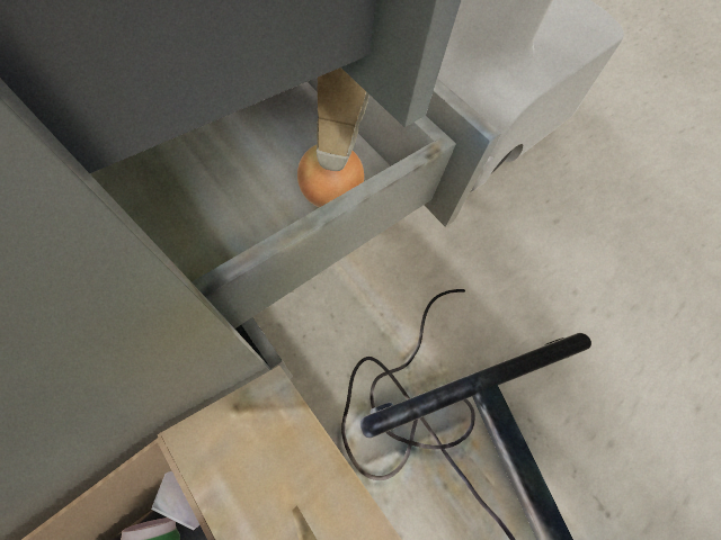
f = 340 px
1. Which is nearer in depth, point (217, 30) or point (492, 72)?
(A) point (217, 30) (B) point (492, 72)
A
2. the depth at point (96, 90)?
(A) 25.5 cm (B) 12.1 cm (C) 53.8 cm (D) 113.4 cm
B
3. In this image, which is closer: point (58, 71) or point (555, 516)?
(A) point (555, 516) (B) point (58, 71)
B
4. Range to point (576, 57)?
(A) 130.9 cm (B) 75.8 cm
B
